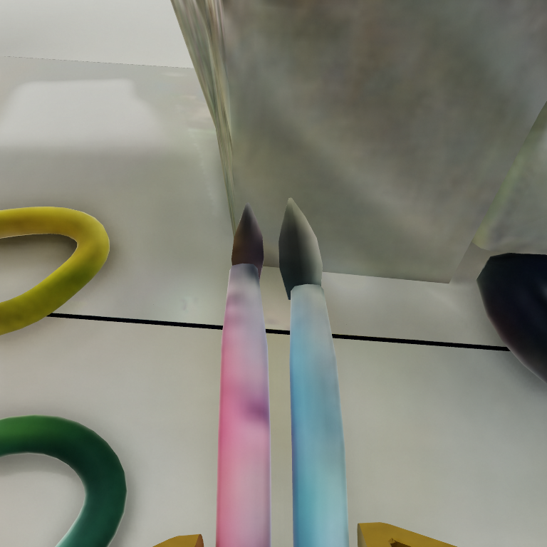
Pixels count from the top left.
1. Give me the depth of the pink blue utensils at pixel x=315, y=379. No need to be exact.
Around 4 inches.
2. From the camera, how far is the spot at pixel x=272, y=275? No need to be exact.
About 8 inches from the camera.
3. Depth check: is the spot at pixel x=491, y=258 in front of the spot at pixel x=122, y=196 from the camera's point of view?
Yes.
4. Which of the spot at pixel x=78, y=240 or the spot at pixel x=483, y=31 is the shorter distance from the camera?
That's the spot at pixel x=483, y=31.
5. What's the range from the camera to the spot at pixel x=301, y=149? No need to be exact.
Maybe 6 inches.
6. Between the spot at pixel x=70, y=243 and the pink blue utensils at pixel x=315, y=379, what's the distance? No need to be exact.
6 inches
7. Would you say the spot at pixel x=70, y=243 lies more than 4 inches from where the camera is?
Yes.
